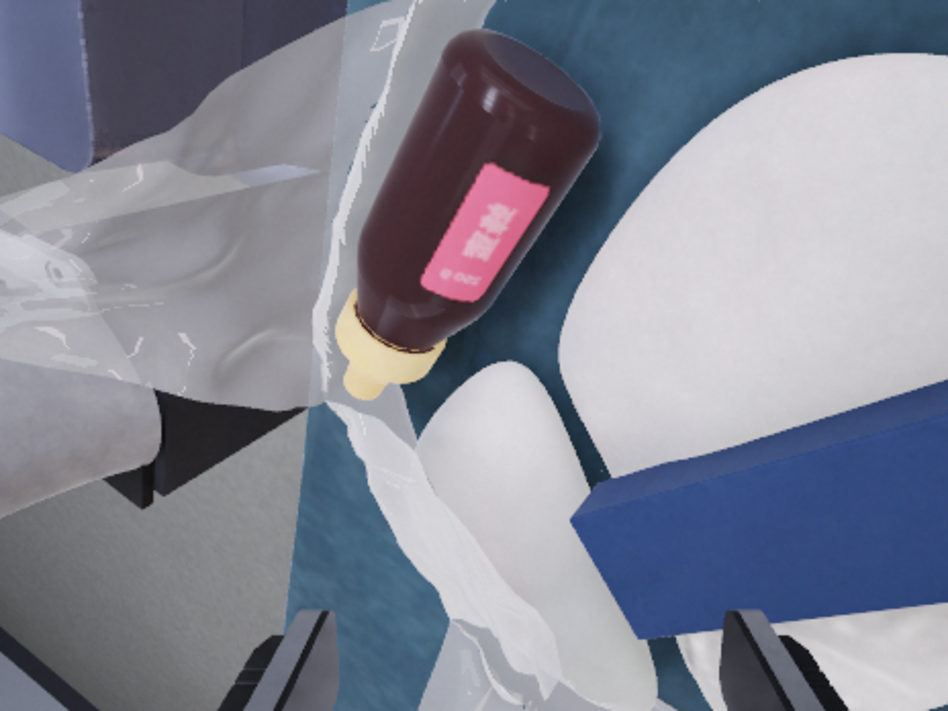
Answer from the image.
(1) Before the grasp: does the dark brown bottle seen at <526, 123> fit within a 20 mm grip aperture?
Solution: No
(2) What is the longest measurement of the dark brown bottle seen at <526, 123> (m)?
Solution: 0.114
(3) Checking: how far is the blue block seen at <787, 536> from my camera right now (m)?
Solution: 0.188
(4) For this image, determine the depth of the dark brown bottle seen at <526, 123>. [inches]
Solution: 7.3
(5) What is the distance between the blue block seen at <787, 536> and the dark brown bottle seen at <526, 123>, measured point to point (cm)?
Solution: 13.9
